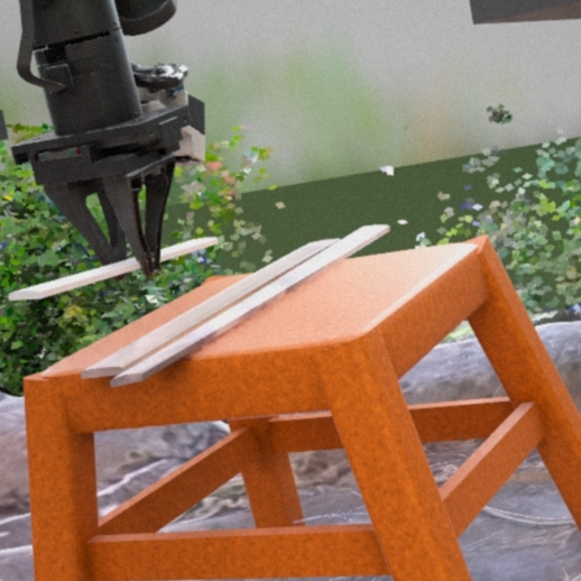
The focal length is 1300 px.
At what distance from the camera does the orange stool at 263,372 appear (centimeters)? 69.4 centimetres
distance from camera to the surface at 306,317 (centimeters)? 74.3 centimetres
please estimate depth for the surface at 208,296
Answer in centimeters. 88.9 centimetres
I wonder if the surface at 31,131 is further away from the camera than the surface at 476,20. yes
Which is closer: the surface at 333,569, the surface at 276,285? the surface at 333,569
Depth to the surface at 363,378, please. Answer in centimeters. 66.5 centimetres
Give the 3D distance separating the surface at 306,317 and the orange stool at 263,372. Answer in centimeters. 6.2 centimetres
